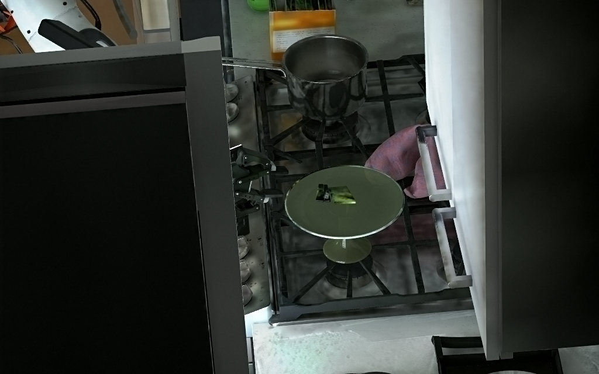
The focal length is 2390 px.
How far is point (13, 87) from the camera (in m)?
3.14
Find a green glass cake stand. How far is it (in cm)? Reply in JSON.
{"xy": [378, 203], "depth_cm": 440.5}
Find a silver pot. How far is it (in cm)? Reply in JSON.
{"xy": [337, 72], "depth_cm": 490.4}
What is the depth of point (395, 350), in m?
4.30
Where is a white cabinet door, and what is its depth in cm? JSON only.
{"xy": [482, 15], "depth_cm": 314.9}
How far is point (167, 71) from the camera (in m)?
3.14
